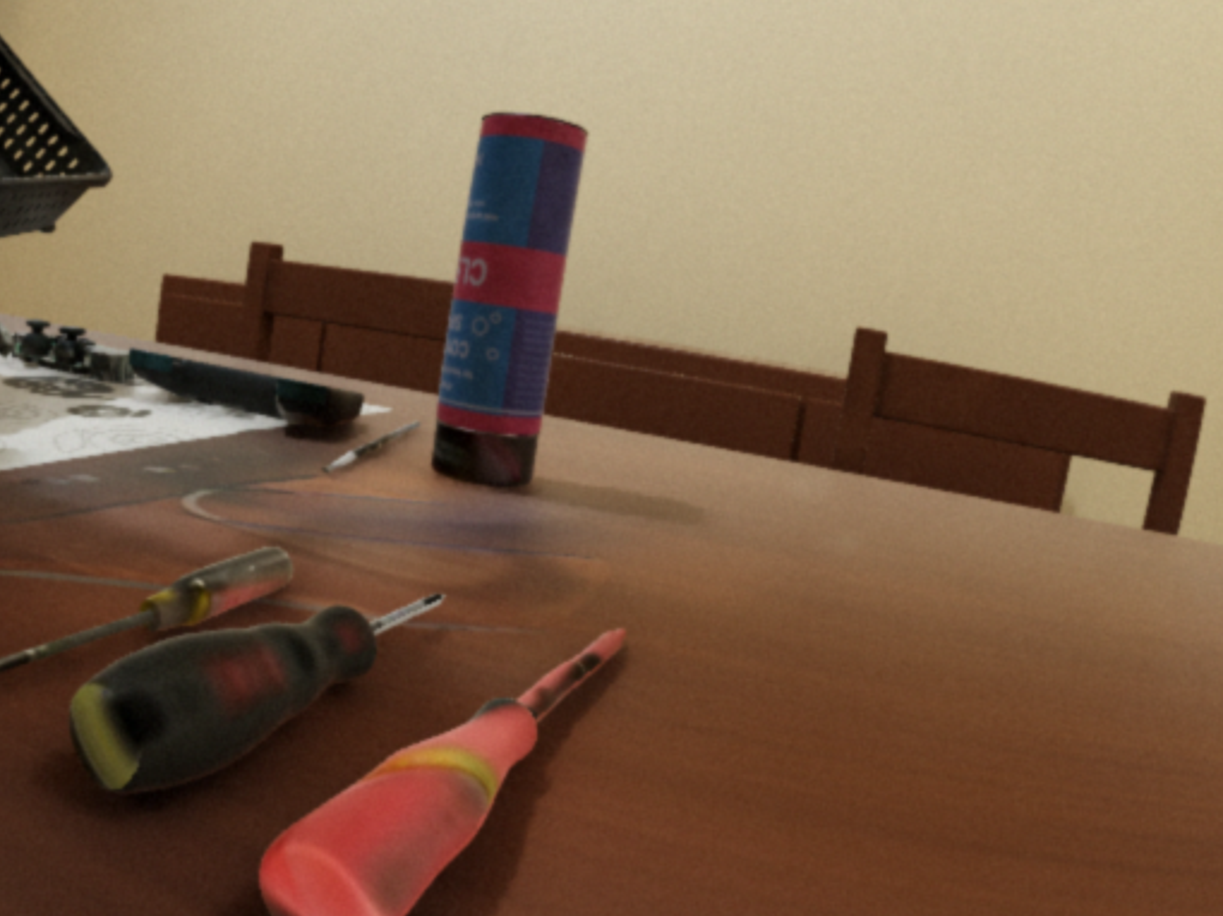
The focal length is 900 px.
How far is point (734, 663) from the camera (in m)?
0.250
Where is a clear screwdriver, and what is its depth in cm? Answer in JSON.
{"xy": [269, 571], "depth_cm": 22.8}
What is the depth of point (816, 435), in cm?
143.5
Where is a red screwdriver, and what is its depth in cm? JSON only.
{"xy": [377, 878], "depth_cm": 10.0}
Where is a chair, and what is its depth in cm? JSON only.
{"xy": [322, 300], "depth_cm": 103.8}
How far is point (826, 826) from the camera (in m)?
0.165
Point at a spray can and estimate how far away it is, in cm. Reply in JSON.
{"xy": [516, 219], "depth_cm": 40.5}
